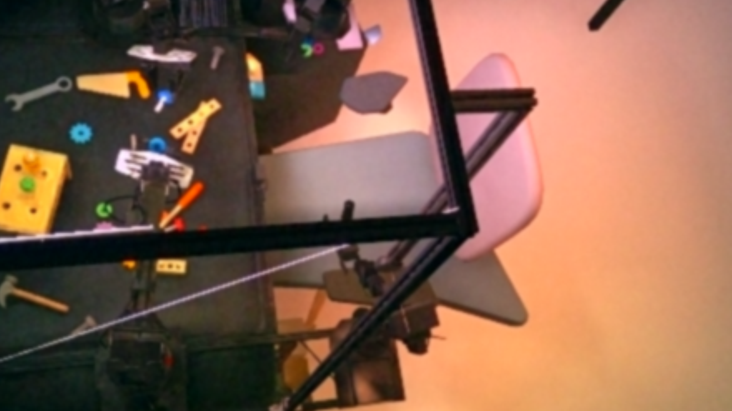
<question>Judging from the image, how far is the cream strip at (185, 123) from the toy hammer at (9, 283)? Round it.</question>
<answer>about 58cm</answer>
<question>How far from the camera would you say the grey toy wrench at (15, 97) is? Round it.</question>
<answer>about 215cm</answer>
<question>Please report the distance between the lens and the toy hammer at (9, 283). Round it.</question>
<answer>about 197cm</answer>
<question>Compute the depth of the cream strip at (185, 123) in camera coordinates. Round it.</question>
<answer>about 223cm</answer>
